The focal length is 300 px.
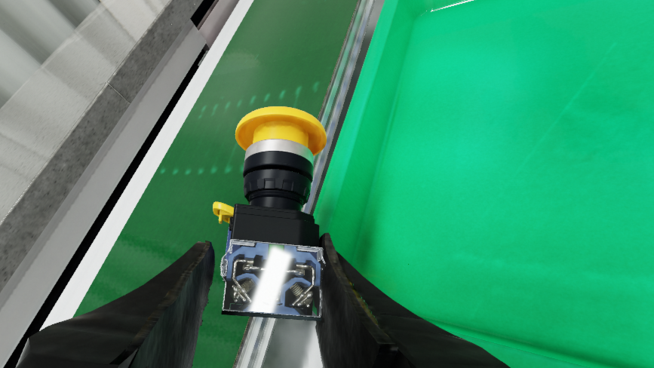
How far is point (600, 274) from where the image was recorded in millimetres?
150

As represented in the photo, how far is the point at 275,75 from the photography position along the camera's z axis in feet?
0.842

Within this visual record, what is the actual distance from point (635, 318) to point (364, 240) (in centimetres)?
11.3

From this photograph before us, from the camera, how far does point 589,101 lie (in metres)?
0.205

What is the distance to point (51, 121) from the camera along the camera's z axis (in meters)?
0.359

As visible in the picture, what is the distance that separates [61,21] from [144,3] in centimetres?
50.1

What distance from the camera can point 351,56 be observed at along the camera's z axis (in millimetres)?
255

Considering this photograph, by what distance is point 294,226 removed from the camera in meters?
0.099

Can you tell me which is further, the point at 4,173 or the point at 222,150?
the point at 4,173

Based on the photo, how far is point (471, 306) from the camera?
0.506 feet

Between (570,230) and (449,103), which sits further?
(449,103)

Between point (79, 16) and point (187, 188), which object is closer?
point (187, 188)

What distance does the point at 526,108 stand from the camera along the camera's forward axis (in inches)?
8.46

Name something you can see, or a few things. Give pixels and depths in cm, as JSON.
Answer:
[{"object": "yellow push button switch", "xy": [284, 256], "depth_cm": 9.4}]

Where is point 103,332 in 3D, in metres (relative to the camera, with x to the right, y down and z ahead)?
(-0.040, 0.026, 0.044)

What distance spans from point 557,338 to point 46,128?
1.794ft

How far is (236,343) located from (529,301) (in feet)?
0.443

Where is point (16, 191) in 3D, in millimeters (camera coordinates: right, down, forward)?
(-345, 8, 270)
